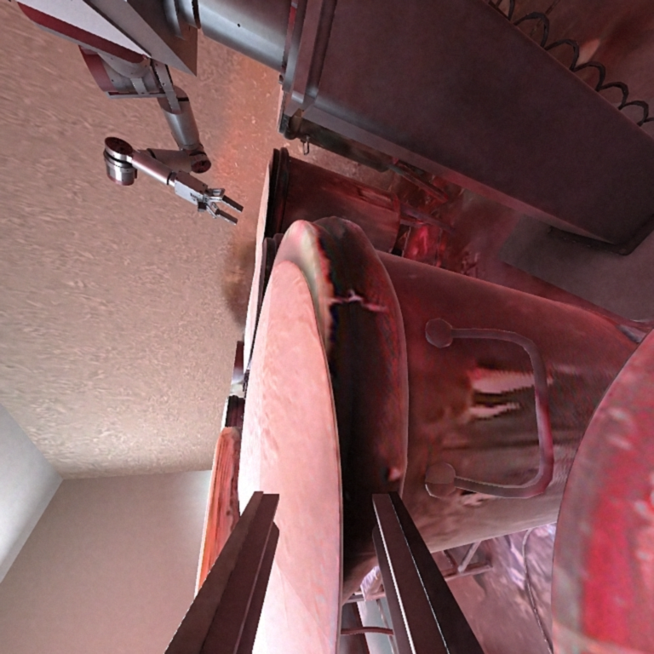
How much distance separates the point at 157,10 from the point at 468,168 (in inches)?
17.17

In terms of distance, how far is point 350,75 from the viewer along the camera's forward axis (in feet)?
0.982

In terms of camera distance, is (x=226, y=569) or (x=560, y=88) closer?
(x=226, y=569)

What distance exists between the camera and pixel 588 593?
115mm

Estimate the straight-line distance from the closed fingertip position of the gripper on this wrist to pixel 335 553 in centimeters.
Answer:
1.8

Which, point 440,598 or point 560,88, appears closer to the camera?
point 440,598

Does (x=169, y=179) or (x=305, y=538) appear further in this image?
(x=169, y=179)

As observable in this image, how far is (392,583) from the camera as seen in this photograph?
0.280 ft

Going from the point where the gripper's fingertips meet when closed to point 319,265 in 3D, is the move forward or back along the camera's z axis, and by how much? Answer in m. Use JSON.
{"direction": "forward", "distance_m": 0.054}

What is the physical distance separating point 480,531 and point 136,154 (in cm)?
105.9

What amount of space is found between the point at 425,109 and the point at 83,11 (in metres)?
0.403

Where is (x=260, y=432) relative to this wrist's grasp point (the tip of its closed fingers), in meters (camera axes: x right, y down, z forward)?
(-0.059, 0.007, 0.103)

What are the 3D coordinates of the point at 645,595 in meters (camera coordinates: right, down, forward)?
(0.143, 0.120, 0.109)

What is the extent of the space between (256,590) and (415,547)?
56mm

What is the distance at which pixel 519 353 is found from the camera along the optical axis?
0.221 meters

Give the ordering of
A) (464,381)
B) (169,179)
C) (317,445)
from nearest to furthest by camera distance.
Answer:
1. (317,445)
2. (464,381)
3. (169,179)

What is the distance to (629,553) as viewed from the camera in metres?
0.111

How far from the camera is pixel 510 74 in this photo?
332 mm

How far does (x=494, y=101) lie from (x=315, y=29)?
0.261 meters

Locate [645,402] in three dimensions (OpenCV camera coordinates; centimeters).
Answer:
(14.4, 3.4, 11.1)

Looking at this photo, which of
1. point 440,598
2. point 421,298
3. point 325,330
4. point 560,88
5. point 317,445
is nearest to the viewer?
point 440,598

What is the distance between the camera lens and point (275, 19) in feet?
0.930

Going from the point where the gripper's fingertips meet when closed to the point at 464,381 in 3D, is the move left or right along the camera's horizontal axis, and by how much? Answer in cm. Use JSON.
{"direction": "right", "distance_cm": 10.5}

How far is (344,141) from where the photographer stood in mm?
966

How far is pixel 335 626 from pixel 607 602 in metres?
0.127

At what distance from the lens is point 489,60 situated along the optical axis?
0.319 meters

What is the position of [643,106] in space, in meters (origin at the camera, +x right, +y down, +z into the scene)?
(0.594, -0.415, 0.458)
